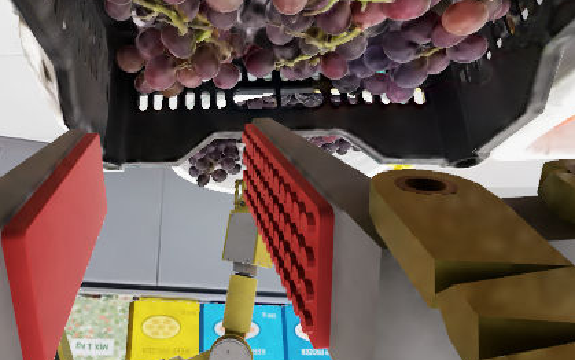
**Question:** camera to pixel <518, 6> longer than camera to pixel <286, 194>? Reply YES or NO.
**Answer:** YES

**Question:** Distance of pixel <472, 340> from the lens? (in centimetres)
**Answer:** About 2.9 cm.

**Question:** Depth of pixel <454, 8> from the viewer? (in centimetres)
**Answer:** Its depth is about 31.5 cm.

**Question:** Please estimate how far pixel <272, 24> lies from pixel <454, 8>. (in centimetres)
**Answer:** The distance is about 13.3 cm.

**Question:** what's the real distance pixel <151, 48> to pixel <286, 194>
(in centimetres)
**Answer:** Around 34.0 cm, point to point.

